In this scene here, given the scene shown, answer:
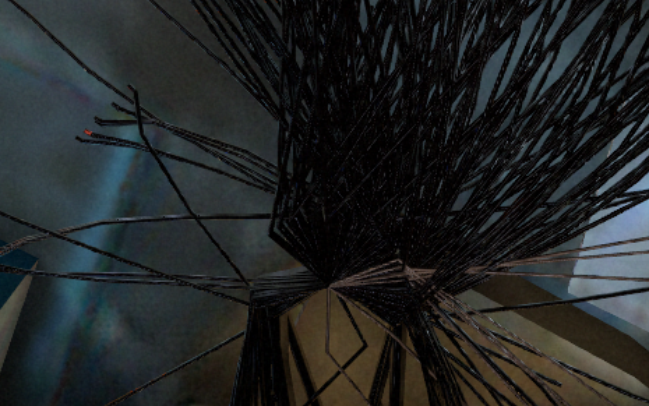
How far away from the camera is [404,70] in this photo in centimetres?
14.6

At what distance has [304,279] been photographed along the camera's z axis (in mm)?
162

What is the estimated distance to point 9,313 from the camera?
0.187m

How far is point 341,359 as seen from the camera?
0.580 ft

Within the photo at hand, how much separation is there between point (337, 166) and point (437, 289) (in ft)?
0.072

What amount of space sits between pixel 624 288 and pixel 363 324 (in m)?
0.041

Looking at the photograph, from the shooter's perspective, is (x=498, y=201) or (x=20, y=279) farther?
(x=20, y=279)

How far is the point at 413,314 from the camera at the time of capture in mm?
158

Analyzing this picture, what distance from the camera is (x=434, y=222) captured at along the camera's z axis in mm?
152

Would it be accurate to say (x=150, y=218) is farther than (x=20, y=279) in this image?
No

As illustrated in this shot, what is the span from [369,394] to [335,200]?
1.46 inches

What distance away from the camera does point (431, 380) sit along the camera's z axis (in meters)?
0.161

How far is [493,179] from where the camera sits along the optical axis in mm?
148

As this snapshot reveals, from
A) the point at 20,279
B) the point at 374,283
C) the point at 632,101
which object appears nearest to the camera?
the point at 632,101

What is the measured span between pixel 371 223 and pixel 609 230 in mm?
40

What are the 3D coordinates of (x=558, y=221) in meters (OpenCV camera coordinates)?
(0.031, 0.002, 0.146)

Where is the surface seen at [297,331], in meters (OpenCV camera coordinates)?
(-0.004, 0.020, 0.176)

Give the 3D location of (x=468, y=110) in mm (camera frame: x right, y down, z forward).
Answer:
(18, -12, 141)

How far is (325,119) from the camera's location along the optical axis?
0.147 metres

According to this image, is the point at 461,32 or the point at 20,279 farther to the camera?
the point at 20,279

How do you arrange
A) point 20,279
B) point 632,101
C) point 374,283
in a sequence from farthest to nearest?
point 20,279
point 374,283
point 632,101
